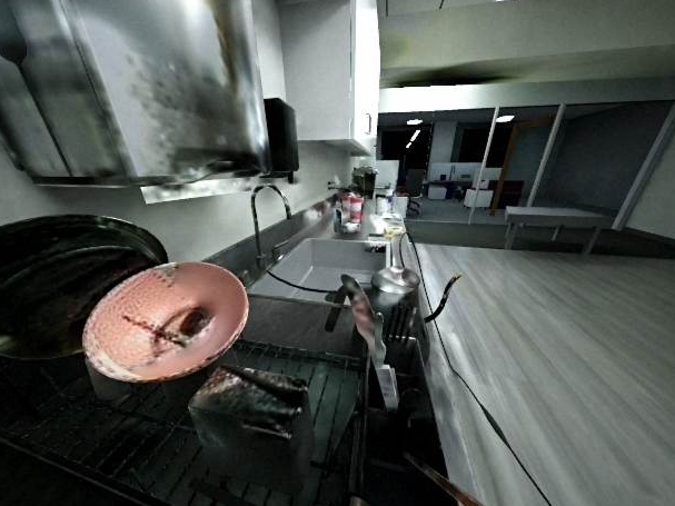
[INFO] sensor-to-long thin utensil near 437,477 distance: 9.4cm
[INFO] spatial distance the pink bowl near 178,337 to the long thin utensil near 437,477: 31.1cm
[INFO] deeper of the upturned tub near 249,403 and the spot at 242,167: the spot at 242,167
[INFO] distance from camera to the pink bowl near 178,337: 27.6cm
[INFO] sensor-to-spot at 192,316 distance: 29.9cm
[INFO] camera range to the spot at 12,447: 8.0cm
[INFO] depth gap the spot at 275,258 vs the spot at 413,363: 56.5cm
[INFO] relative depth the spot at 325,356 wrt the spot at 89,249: 13.5cm
